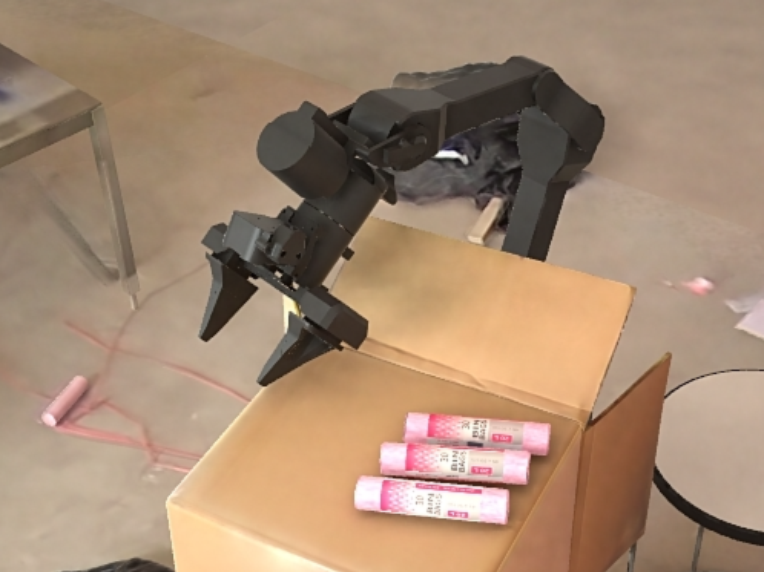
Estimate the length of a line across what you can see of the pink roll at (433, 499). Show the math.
Actual size ≈ 12.4 cm
Endpoints: (354, 491), (509, 507)
Apparent size = √((509 - 354)² + (507 - 491)²) = 156 px
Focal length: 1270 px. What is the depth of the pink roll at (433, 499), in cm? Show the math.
Distance from the camera = focal length · actual size / apparent size = 1270 · 12.4 / 156 = 100.9 cm
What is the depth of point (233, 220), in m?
1.089
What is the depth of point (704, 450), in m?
1.553
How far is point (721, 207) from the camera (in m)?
2.712
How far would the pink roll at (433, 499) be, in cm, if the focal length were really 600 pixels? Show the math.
Distance from the camera = focal length · actual size / apparent size = 600 · 12.4 / 156 = 47.7 cm
